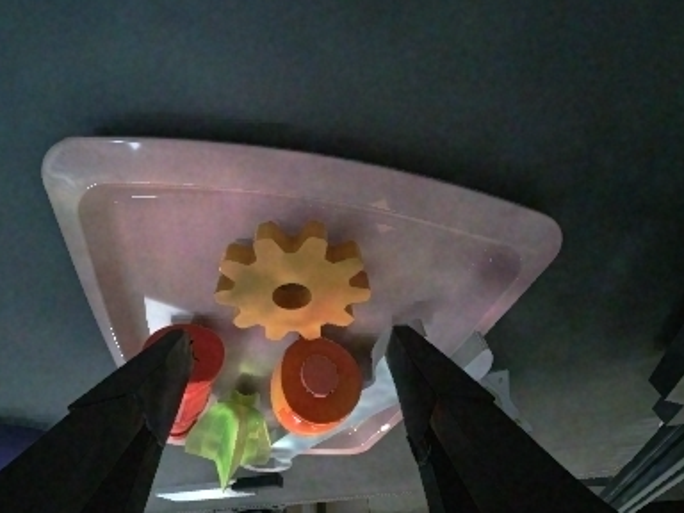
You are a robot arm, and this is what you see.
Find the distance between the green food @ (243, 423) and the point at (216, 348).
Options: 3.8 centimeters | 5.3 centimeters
5.3 centimeters

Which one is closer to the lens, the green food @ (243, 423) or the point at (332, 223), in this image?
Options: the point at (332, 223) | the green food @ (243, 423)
the point at (332, 223)

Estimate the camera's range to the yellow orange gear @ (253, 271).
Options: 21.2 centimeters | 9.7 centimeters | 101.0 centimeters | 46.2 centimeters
9.7 centimeters

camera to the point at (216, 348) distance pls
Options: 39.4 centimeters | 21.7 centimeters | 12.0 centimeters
12.0 centimeters

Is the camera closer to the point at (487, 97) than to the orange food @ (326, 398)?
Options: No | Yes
Yes

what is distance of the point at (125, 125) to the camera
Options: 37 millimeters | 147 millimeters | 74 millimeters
74 millimeters

